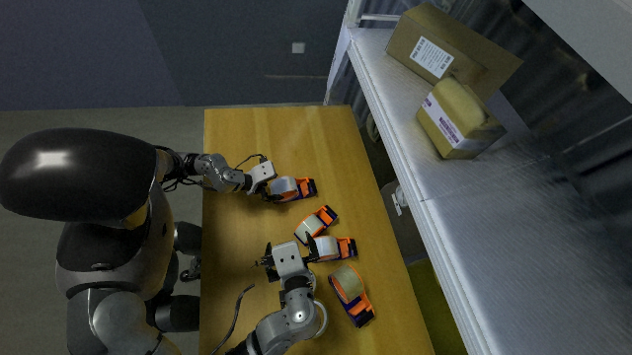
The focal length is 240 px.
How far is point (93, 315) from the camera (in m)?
0.329
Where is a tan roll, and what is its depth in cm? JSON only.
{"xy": [345, 273], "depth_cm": 65.0}
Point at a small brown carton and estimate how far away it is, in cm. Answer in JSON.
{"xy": [467, 138], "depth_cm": 58.5}
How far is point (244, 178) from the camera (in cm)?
64.0
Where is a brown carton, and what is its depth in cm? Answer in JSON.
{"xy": [444, 48], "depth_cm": 72.6}
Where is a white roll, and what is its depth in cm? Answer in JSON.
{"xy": [276, 184], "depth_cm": 75.2}
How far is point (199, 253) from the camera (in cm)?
92.0
